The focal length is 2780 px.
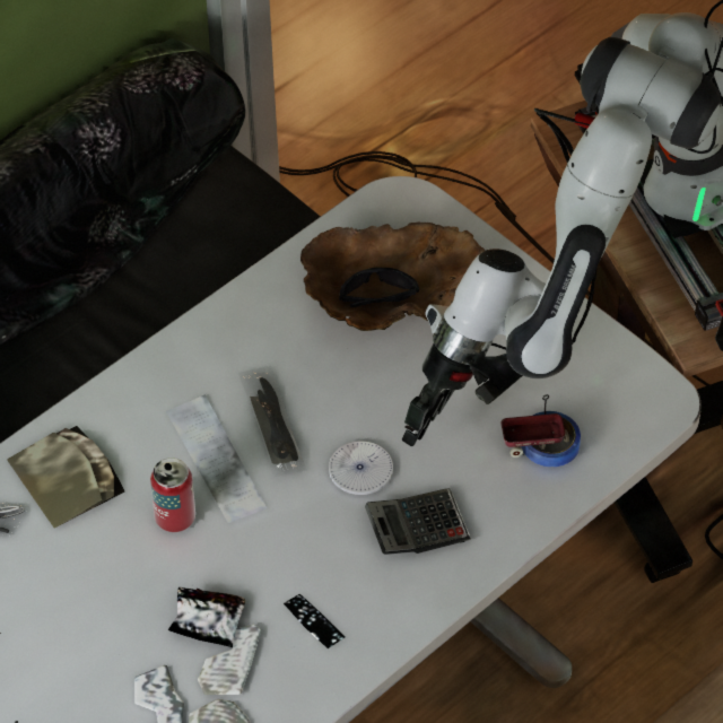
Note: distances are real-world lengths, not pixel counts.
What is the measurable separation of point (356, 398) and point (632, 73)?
2.495 ft

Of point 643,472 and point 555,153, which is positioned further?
point 555,153

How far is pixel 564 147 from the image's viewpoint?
4.383m

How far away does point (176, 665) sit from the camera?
13.917 ft

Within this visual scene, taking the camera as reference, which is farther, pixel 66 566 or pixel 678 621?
pixel 678 621

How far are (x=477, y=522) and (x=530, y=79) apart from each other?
182.1cm

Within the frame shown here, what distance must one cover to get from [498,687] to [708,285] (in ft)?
2.961

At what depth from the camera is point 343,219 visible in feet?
15.799

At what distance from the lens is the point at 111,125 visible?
4.966 metres

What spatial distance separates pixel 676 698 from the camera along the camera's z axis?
199.04 inches

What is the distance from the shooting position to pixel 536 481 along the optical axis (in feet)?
14.628

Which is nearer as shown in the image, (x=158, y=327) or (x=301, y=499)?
(x=301, y=499)

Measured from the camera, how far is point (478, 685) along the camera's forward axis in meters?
5.078

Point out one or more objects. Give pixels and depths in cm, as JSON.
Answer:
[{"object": "black sunglasses", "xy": [353, 284], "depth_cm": 468.8}, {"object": "olive rectangular slab", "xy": [62, 456], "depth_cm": 447.6}, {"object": "crumpled wrapper", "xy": [202, 607], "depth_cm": 427.4}, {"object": "calculator", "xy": [407, 519], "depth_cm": 439.4}, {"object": "white paper strip", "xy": [224, 485], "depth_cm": 445.5}, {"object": "floral cushion", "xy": [112, 156], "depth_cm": 497.5}]

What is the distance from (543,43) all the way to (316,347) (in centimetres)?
165.1

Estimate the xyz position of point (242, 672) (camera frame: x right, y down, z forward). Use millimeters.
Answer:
(-181, 473, 4223)

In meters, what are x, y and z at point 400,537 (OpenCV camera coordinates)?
(0.061, 0.276, 4.368)

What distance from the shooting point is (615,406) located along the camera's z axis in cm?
455.5
